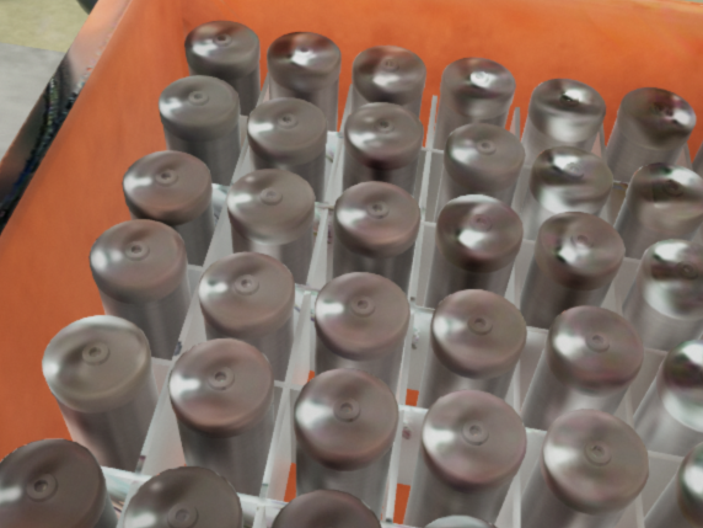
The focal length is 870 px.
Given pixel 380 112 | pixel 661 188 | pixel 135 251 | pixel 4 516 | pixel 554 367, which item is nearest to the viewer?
pixel 4 516

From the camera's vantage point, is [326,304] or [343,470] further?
[326,304]

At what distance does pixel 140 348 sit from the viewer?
0.940ft

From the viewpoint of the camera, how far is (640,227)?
1.148 feet

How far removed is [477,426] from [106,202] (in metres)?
0.178

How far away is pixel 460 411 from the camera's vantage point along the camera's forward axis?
276 mm

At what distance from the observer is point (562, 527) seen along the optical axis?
0.276m

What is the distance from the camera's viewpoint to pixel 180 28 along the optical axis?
1.373ft

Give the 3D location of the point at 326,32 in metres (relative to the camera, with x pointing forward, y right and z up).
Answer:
(0.410, -0.012, 0.108)

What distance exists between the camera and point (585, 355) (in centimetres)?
29.3

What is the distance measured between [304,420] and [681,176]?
192 mm

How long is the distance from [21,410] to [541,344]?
0.626 ft

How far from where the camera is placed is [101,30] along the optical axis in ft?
1.143

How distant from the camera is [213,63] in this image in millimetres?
388

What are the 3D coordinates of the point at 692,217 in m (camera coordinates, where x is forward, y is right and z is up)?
(0.339, 0.135, 0.019)

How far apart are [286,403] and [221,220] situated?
92 millimetres

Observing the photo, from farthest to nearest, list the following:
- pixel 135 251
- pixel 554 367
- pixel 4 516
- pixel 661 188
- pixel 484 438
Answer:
pixel 661 188
pixel 135 251
pixel 554 367
pixel 484 438
pixel 4 516

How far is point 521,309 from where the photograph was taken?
354 mm

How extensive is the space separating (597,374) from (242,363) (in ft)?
0.388

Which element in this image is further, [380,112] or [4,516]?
[380,112]

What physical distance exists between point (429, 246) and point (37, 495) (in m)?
0.190

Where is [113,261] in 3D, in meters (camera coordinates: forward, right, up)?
(0.311, -0.084, 0.001)

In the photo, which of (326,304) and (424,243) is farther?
(424,243)
